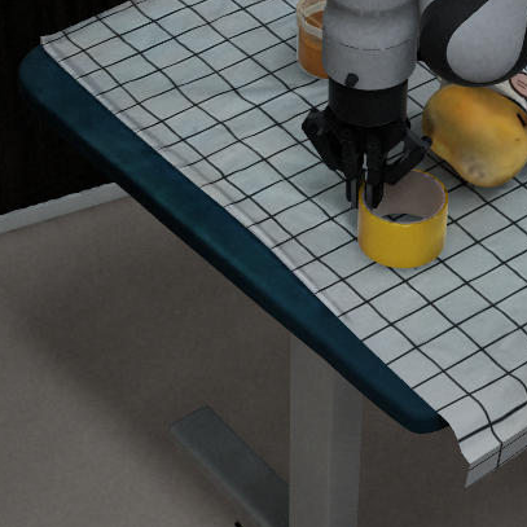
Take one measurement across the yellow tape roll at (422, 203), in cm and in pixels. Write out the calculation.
True size ≈ 8.5 cm
Opposite edges: (358, 218), (446, 218)
Size in pixels = 446 - 358 = 88 px
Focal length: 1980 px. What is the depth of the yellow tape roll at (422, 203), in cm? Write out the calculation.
Depth = focal length * true size / size in pixels = 1980 * 8.5 / 88 = 191.2 cm
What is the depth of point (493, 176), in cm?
200.2
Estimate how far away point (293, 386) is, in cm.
235.4
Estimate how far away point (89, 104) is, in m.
2.126
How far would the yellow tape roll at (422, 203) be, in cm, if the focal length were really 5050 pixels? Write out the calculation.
Depth = focal length * true size / size in pixels = 5050 * 8.5 / 88 = 487.8 cm
